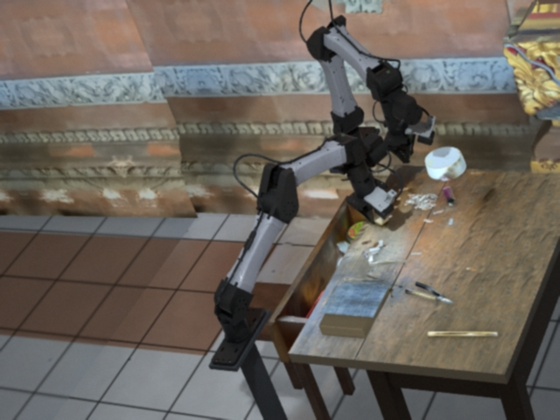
Q1. Estimate the camera's range to the white round plastic container at pixel x=454, y=164.
A1. 3.39 metres

Q2. Which of these two is further from the camera: the blue-grey textured sheet at pixel x=346, y=301, the point at x=264, y=286?
A2. The point at x=264, y=286

Q3. In this picture, how far from the camera is the brown rectangular block at pixel x=358, y=329?
A3. 2.98 metres

Q4. Say whether the point at x=378, y=220 is located less than 1 metre from the camera that shot this. Write 1 for yes and 0 for no.
A4. 0

